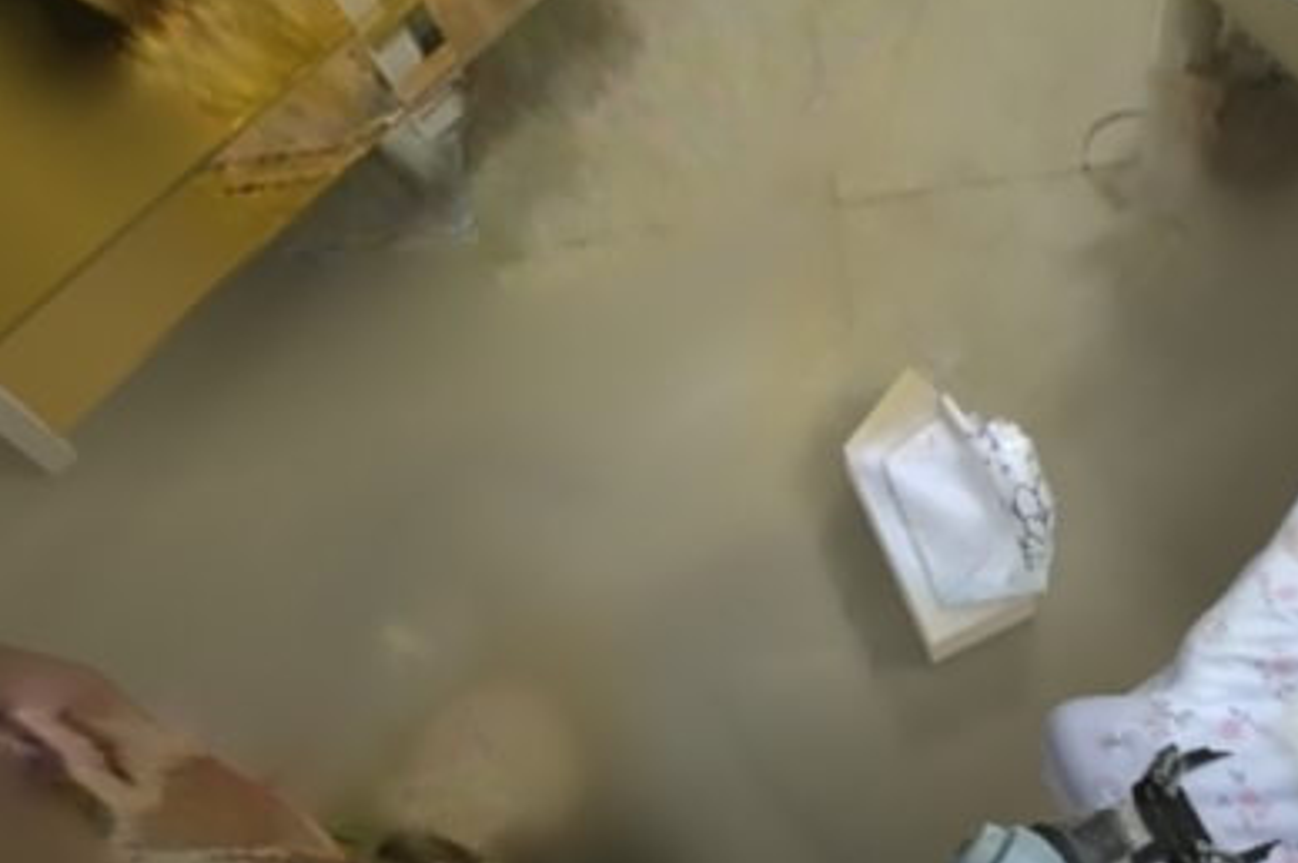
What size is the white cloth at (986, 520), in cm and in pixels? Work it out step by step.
True size ≈ 21.5 cm
Opposite edges: (943, 416), (1017, 594)
Size in pixels = √((1017 − 943)² + (594 − 416)²) = 193 px
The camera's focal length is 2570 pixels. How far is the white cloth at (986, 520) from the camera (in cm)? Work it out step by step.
Distance = focal length × true size ÷ size in pixels = 2570 × 21.5 ÷ 193 = 286.3 cm
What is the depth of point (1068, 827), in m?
2.168
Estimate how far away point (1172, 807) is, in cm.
224.0
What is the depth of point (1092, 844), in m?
2.141
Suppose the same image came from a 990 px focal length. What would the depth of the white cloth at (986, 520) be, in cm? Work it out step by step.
Distance = focal length × true size ÷ size in pixels = 990 × 21.5 ÷ 193 = 110.3 cm
